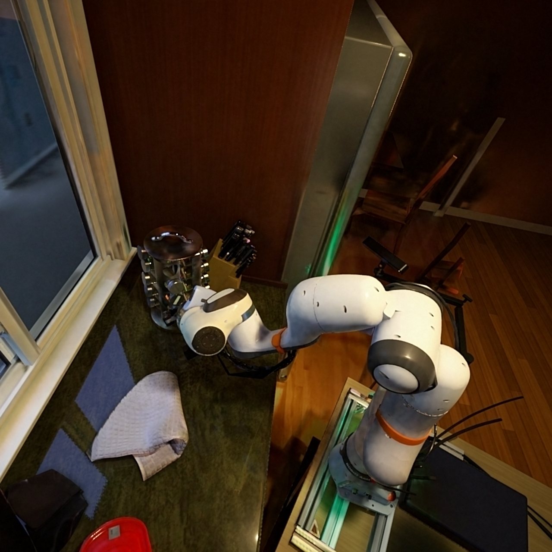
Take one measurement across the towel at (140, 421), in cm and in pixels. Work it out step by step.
Physical size ~ 22.6 cm
Opposite edges: (116, 405), (182, 451)
Size in the image = sqrt((182 - 116)**2 + (451 - 405)**2) = 80 px
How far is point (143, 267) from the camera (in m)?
1.048
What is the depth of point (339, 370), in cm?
221.0
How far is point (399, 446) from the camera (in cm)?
69.7
